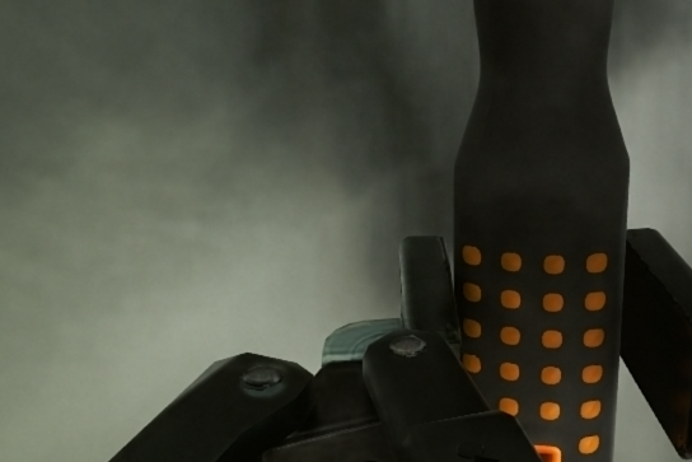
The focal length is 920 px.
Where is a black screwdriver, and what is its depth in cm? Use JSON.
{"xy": [545, 0], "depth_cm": 13.0}
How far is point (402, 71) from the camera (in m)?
0.189
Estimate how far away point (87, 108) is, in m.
0.187
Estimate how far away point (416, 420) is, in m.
0.100
